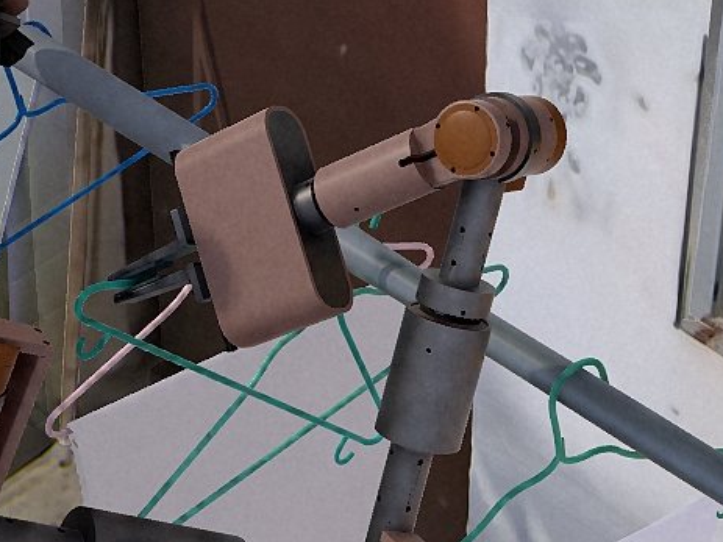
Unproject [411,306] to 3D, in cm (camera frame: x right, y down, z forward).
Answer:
(3.3, 2.4, 162.5)

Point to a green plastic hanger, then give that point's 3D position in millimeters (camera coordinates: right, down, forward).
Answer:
(558,456), at (146, 138, 1811)

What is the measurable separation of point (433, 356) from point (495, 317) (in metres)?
0.227

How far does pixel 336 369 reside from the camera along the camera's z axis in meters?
2.149

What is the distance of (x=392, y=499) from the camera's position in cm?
163.8

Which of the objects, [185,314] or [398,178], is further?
[185,314]

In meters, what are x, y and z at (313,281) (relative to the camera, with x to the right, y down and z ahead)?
(-0.032, 0.007, 1.603)

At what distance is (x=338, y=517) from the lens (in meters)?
2.247

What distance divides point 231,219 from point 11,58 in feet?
1.398

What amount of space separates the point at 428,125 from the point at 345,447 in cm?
68.9

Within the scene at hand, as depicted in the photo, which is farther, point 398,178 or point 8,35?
point 8,35

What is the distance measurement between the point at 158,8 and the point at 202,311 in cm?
51.5

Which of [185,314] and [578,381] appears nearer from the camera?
[578,381]

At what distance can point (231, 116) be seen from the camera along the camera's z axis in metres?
3.362

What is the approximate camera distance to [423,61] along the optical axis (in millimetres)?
2957

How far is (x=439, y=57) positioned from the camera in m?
2.928

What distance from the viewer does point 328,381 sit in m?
2.152

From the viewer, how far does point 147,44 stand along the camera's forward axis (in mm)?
3458
